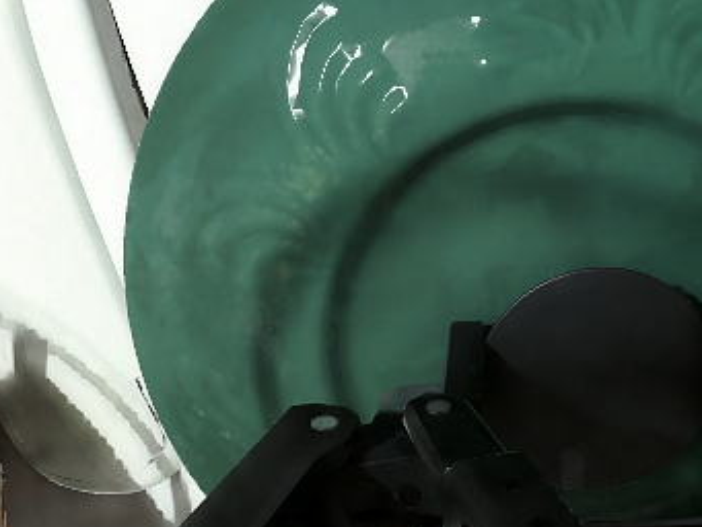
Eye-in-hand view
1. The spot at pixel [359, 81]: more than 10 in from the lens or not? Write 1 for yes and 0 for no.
0
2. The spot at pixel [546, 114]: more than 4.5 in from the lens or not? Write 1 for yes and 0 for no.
1
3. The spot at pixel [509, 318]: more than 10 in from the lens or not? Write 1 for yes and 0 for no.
0
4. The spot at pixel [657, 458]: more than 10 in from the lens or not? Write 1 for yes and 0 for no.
0
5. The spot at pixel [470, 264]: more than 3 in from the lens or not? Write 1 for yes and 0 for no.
1
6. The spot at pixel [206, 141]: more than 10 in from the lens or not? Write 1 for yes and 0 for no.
0
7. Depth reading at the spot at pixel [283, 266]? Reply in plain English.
The estimated depth of the spot at pixel [283, 266] from the camera is 6.6 in.
